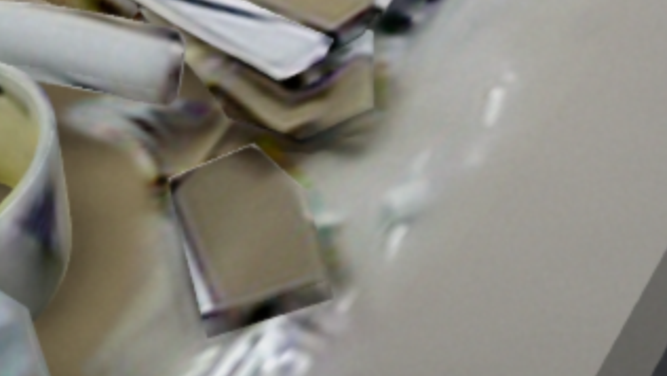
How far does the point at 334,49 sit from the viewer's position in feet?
2.083

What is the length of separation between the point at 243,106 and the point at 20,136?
0.065 m

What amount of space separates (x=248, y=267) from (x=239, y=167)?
45 mm

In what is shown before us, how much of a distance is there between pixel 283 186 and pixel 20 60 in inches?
3.31

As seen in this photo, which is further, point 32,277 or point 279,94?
point 279,94

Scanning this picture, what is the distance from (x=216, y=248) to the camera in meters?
0.587

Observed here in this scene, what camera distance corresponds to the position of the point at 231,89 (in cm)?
63.3

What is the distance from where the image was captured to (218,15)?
2.104 feet

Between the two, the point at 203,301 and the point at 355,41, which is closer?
the point at 203,301

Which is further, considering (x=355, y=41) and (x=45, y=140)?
(x=355, y=41)

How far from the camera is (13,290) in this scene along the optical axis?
22.55 inches

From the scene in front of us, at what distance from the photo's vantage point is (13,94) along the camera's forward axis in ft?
1.986

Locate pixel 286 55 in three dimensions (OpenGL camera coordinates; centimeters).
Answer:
(-1.4, 3.9, -62.5)

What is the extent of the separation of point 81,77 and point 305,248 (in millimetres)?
86

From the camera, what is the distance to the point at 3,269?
56.7 centimetres

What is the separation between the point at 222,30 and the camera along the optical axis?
636 millimetres

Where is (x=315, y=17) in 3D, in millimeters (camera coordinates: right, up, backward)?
(-5, 51, -645)
